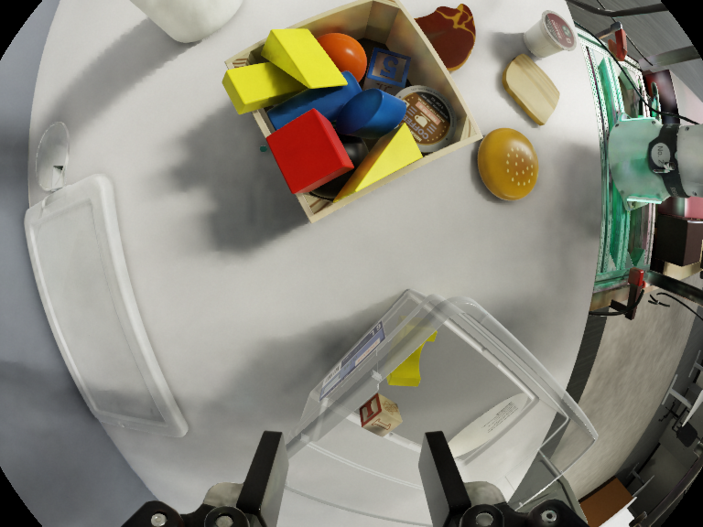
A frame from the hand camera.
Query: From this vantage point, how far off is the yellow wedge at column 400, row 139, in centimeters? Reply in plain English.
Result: Looks like 15.8 cm.
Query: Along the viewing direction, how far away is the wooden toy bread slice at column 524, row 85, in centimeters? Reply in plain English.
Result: Around 20.2 cm.
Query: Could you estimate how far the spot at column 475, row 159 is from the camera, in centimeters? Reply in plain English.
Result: Its depth is about 22.7 cm.
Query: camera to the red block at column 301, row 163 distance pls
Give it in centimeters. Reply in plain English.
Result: Maybe 14.5 cm.
